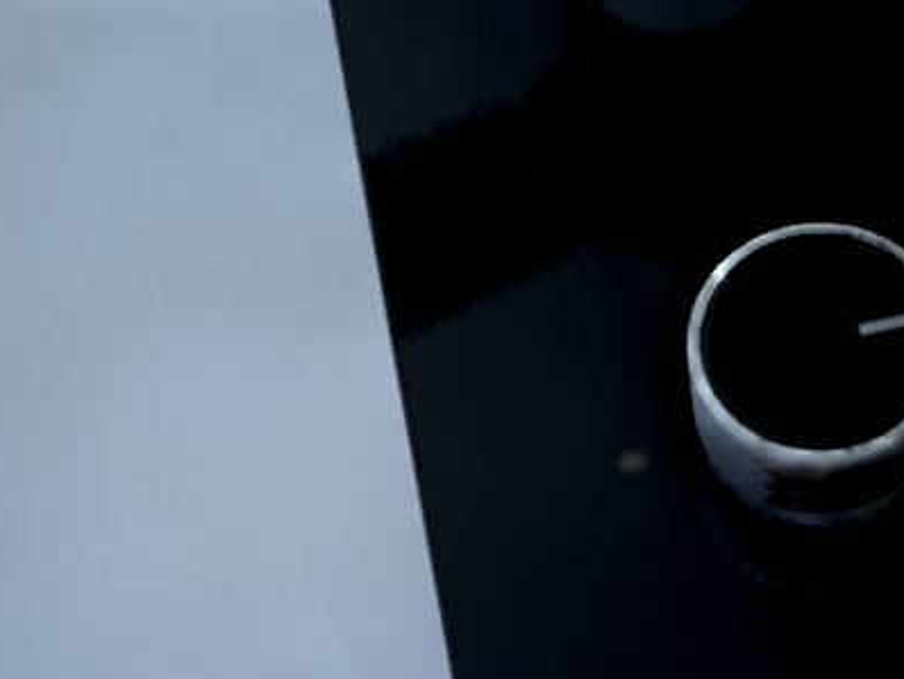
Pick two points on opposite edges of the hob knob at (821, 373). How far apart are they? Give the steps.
True size ≈ 4.2 cm
Opposite edges: (821, 222), (821, 512)
Apparent size = 512 - 222 = 290 px
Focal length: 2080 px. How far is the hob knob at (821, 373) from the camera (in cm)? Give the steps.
Depth = focal length · true size / apparent size = 2080 · 4.2 / 290 = 30.1 cm
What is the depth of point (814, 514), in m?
0.318
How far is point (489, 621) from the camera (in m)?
0.324
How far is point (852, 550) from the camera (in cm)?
31.7
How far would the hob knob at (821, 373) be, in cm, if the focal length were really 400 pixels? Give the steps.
Depth = focal length · true size / apparent size = 400 · 4.2 / 290 = 5.8 cm
